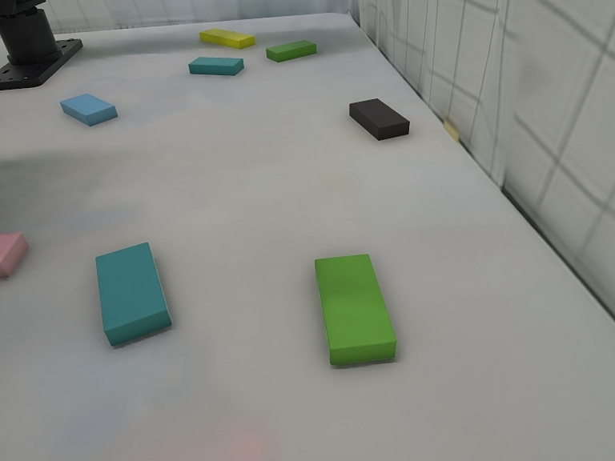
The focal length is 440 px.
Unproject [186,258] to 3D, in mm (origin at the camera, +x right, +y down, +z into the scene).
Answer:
(-75, 17, 273)

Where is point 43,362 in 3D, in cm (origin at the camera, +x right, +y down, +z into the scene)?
(-12.9, 6.5, 21.5)

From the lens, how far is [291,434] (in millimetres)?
180

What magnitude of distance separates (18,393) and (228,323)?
0.10m

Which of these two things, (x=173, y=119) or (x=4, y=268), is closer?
(x=4, y=268)

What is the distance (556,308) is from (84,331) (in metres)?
0.24

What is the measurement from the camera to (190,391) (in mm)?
198

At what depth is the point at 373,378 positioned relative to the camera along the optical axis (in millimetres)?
199

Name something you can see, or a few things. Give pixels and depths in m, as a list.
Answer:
- teal block [118, 277]: 0.243 m
- light blue block [85, 102]: 0.463 m
- yellow block [224, 39]: 0.653 m
- black block [377, 125]: 0.382 m
- green block [341, 289]: 0.227 m

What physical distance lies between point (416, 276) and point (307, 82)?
0.34 metres

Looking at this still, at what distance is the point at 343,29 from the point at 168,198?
50.8cm

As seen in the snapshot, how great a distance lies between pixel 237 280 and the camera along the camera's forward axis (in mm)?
254

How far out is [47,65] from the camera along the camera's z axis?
59.2cm

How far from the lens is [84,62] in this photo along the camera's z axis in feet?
2.07

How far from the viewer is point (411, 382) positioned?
196 mm

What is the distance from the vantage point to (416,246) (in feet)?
0.89

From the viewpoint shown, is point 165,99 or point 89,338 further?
point 165,99
